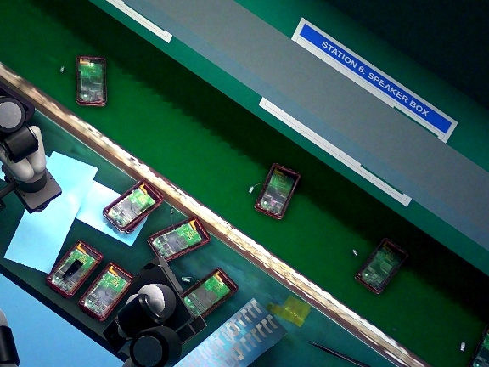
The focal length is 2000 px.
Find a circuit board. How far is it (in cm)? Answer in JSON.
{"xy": [283, 192], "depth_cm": 379.7}
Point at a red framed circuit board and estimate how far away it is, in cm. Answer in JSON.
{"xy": [87, 67], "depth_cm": 386.4}
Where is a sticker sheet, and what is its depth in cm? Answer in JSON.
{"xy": [260, 336], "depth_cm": 363.1}
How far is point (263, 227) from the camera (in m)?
3.766
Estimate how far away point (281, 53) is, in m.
2.955
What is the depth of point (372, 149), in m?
2.897
